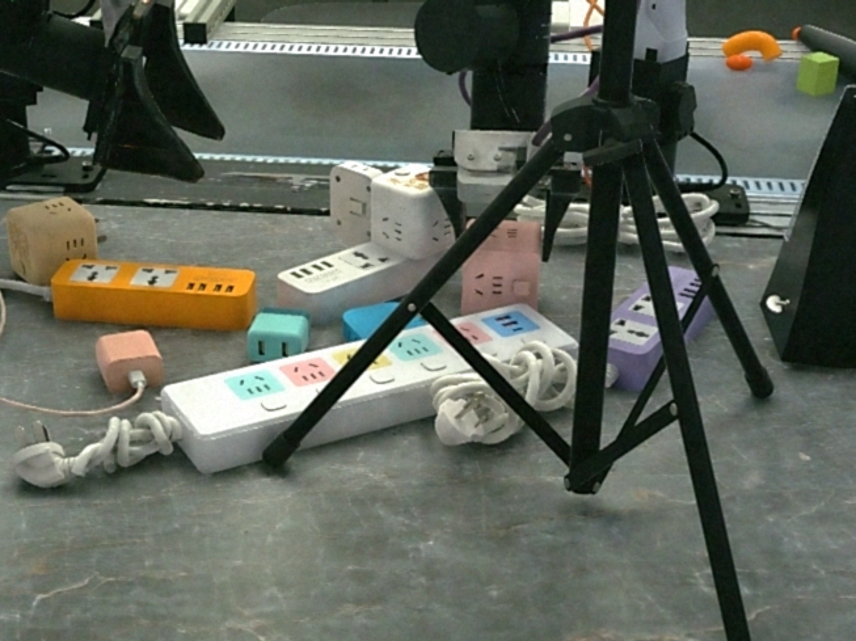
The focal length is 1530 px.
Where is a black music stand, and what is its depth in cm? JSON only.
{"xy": [619, 155], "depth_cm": 83.9}
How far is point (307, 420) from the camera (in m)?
1.000
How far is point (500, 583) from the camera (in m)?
0.916
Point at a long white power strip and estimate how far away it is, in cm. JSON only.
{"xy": [207, 416], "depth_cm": 102.9}
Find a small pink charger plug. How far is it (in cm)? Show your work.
Position in the image: (135, 358)
Opposite edges: (99, 366), (160, 357)
Size in the image = sqrt((160 - 99)**2 + (366 - 357)**2) = 62 px
Real size ~ 4.5 cm
Distance from the camera = focal length * real size / size in the image = 1530 * 4.5 / 62 = 111.0 cm
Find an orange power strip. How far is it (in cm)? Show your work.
Position in the image: (113, 296)
Opposite edges: (44, 287), (256, 301)
Size in the image = sqrt((256 - 44)**2 + (301 - 287)**2) = 212 px
Real size ~ 17.5 cm
Distance from the camera = focal length * real size / size in the image = 1530 * 17.5 / 212 = 126.3 cm
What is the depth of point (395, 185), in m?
1.236
